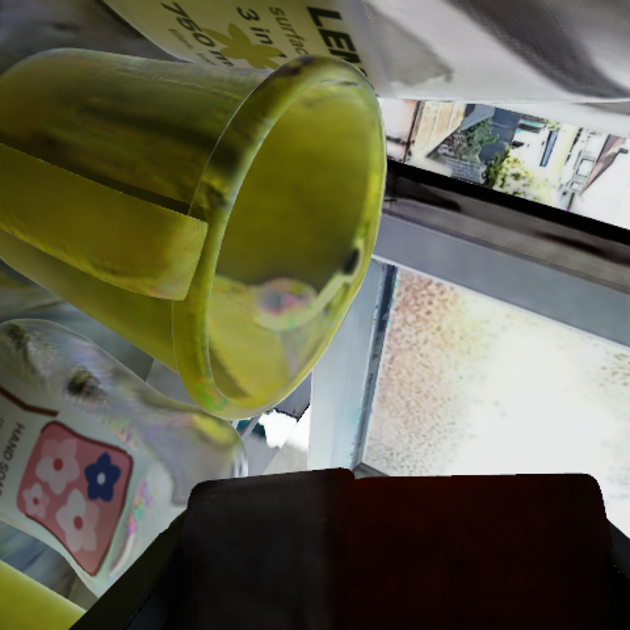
Operator: Along the approach direction, how far is the yellow jug at (260, 184) past the fingertips?
A. 14.6 inches
B. 7.7 inches
Robot: B
Operator: How far left/right must the TCP travel to sit in line with the yellow jug at (260, 184)?
A. right: 2.5 inches
B. left: 2.5 inches
Robot: B
